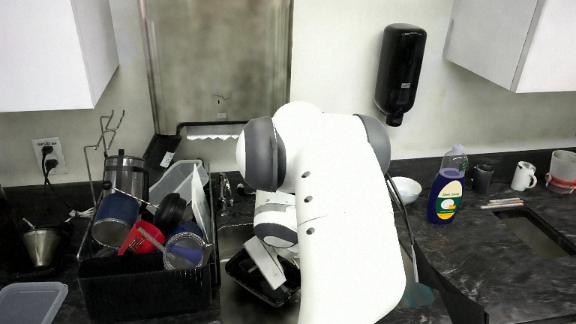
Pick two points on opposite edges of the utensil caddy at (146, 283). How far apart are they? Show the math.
Real span ≈ 25.6 cm
Endpoints: (81, 290), (210, 277)
Apparent span = √((210 − 81)² + (290 − 277)²) = 130 px
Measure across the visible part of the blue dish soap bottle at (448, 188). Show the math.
Real span ≈ 10.0 cm
Endpoints: (432, 183), (463, 193)
Apparent span = √((463 − 432)² + (193 − 183)²) = 33 px
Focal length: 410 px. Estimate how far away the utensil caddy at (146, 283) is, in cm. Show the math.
Depth = focal length × real span ÷ apparent span = 410 × 25.6 ÷ 130 = 80.7 cm
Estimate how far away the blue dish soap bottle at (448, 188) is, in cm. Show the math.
Depth = focal length × real span ÷ apparent span = 410 × 10.0 ÷ 33 = 124.2 cm
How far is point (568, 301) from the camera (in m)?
1.005
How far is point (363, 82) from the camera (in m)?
1.246
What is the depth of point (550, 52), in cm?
93.5
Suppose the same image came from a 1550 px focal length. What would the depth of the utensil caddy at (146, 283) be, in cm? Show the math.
Depth = focal length × real span ÷ apparent span = 1550 × 25.6 ÷ 130 = 305.2 cm
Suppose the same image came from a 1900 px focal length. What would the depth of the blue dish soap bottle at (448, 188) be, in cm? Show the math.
Depth = focal length × real span ÷ apparent span = 1900 × 10.0 ÷ 33 = 575.8 cm
